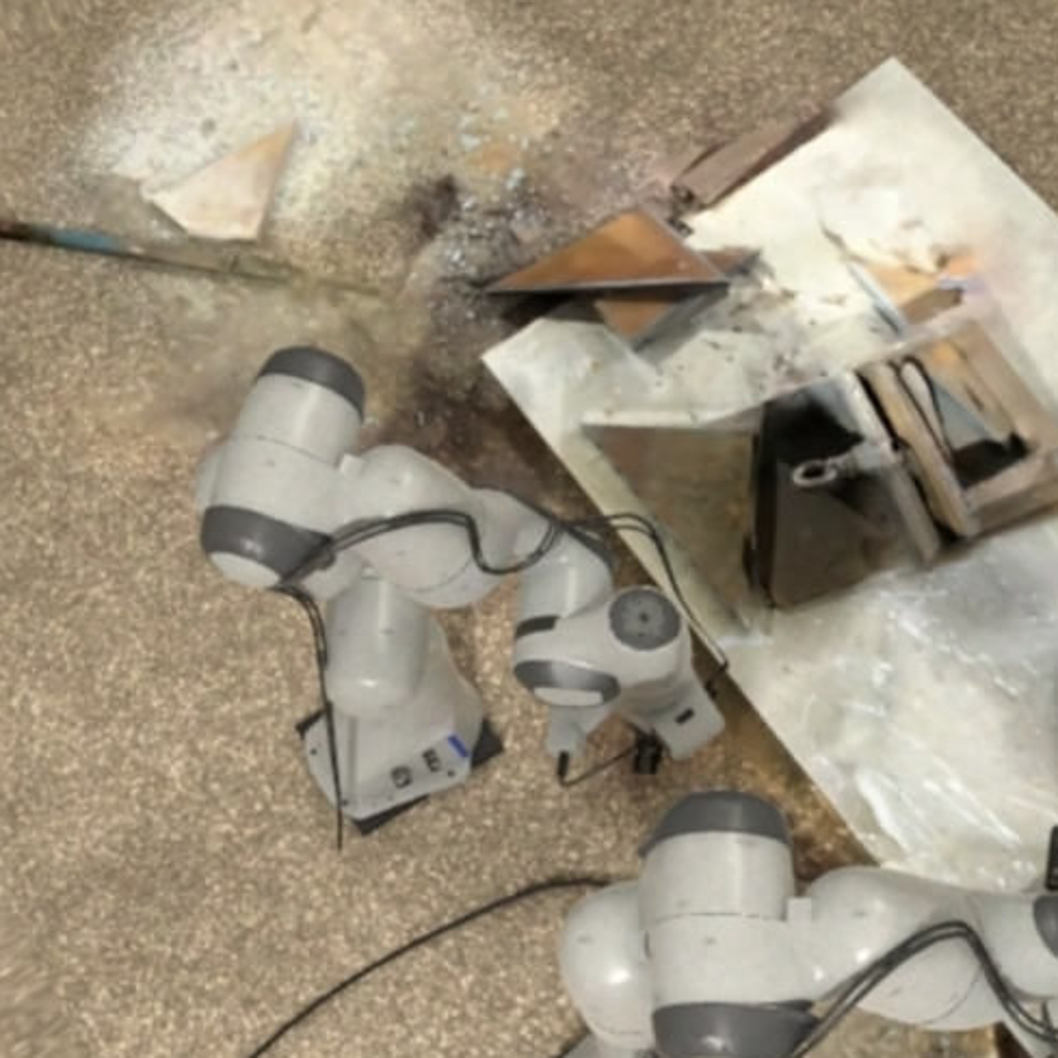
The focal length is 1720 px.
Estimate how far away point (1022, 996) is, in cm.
127.5
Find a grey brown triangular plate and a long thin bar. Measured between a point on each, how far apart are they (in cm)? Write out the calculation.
Grey brown triangular plate: pixel (699, 487), depth ≈ 215.2 cm
Long thin bar: pixel (223, 267), depth ≈ 244.0 cm
Difference in the image plane ≈ 70.9 cm
Depth difference = 244.0 − 215.2 = 28.8 cm
Straight-line distance = √(difference in the image plane² + depth difference²) = √(70.9² + 28.8²) = 76.5 cm
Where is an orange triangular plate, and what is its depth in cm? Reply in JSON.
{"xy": [585, 260], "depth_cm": 229.6}
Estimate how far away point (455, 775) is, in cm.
207.6
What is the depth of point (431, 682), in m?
1.91
